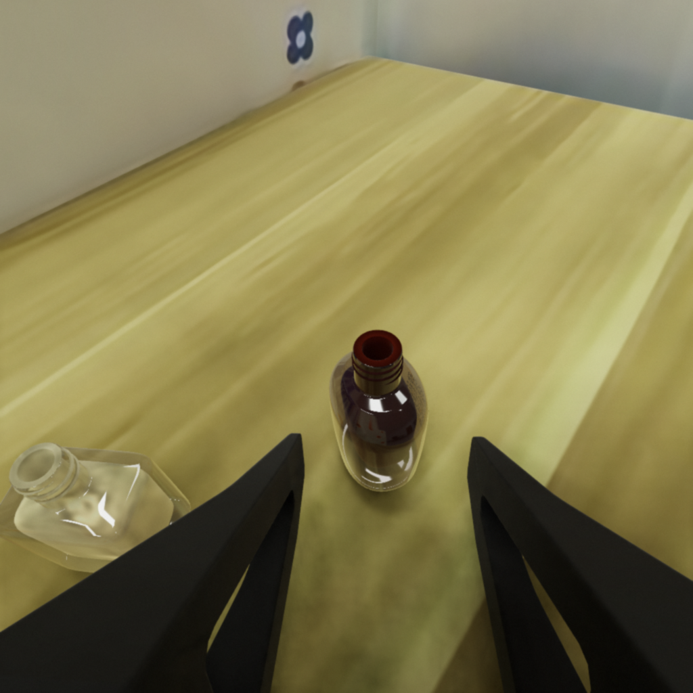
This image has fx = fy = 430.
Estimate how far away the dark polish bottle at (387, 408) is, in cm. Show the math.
Real size ≈ 2.6 cm
Edges: (332, 420), (427, 401)
Size in the image = √((427 − 332)² + (420 − 401)²) = 97 px
Depth = focal length × real size / size in the image = 430 × 2.6 / 97 = 11.5 cm
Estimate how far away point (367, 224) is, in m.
0.229
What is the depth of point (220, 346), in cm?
17.9
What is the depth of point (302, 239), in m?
0.223
